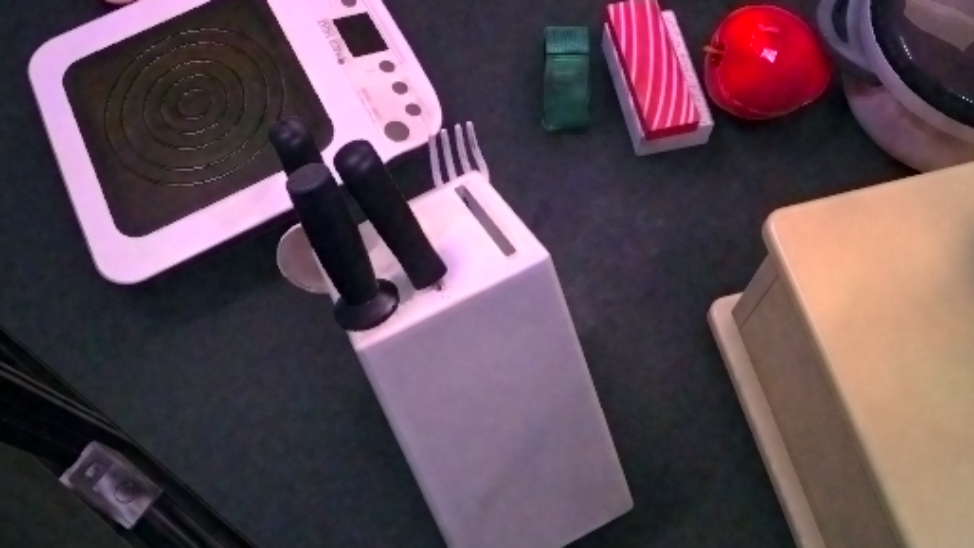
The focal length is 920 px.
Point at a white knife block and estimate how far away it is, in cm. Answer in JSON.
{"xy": [489, 420], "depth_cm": 32.2}
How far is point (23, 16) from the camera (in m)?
0.541
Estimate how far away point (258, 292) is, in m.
0.449
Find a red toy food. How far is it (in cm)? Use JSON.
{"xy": [770, 80], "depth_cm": 42.6}
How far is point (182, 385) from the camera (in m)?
0.431
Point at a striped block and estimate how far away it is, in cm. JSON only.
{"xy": [669, 101], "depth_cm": 43.9}
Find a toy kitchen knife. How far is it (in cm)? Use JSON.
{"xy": [389, 200], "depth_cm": 28.4}
